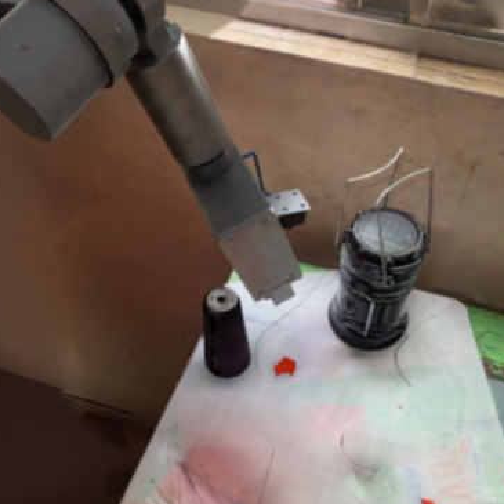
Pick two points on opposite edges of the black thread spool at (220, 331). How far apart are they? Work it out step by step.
True size ≈ 4.3 cm
Endpoints: (203, 333), (245, 330)
Apparent size = √((245 − 203)² + (333 − 330)²) = 42 px
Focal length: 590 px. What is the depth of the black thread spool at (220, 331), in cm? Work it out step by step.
Distance from the camera = focal length × true size / apparent size = 590 × 4.3 / 42 = 60.4 cm
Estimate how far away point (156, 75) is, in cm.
34.1
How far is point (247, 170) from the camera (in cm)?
41.7
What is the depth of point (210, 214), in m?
0.41
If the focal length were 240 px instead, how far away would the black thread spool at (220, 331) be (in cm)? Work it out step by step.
Distance from the camera = focal length × true size / apparent size = 240 × 4.3 / 42 = 24.6 cm
